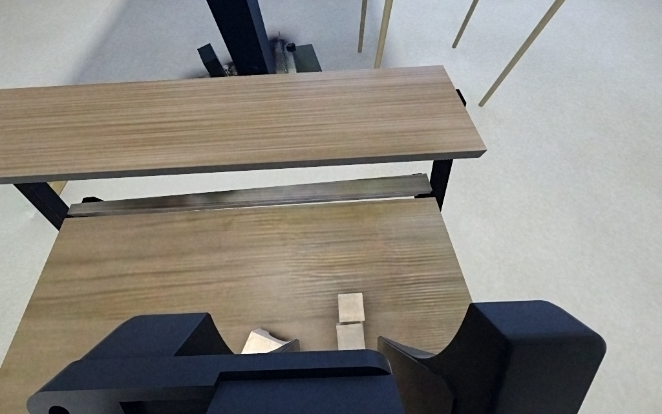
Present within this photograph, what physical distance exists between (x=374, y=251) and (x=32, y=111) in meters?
0.50

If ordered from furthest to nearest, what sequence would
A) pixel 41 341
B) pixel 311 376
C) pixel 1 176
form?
pixel 41 341, pixel 1 176, pixel 311 376

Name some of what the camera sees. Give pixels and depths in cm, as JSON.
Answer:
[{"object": "light wooden block", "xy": [352, 306], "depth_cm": 23.9}]

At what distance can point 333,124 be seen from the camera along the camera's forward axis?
251 mm

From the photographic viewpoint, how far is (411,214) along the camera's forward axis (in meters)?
0.34

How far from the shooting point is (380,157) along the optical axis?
0.764 feet

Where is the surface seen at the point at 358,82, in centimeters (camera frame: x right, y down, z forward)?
(3.7, -16.9, 28.0)

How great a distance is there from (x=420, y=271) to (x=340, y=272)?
0.12m

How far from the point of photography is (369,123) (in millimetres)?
251

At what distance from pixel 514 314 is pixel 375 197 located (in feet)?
1.08

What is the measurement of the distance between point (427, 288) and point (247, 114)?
0.34 meters

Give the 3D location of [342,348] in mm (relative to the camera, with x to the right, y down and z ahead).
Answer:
(12, 153, 222)

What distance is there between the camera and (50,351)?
272 mm

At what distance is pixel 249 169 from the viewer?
0.787 feet

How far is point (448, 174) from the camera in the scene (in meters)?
0.34

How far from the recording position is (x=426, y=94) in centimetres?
26.8

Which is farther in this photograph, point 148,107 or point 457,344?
point 148,107

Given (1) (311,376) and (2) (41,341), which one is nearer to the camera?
(1) (311,376)
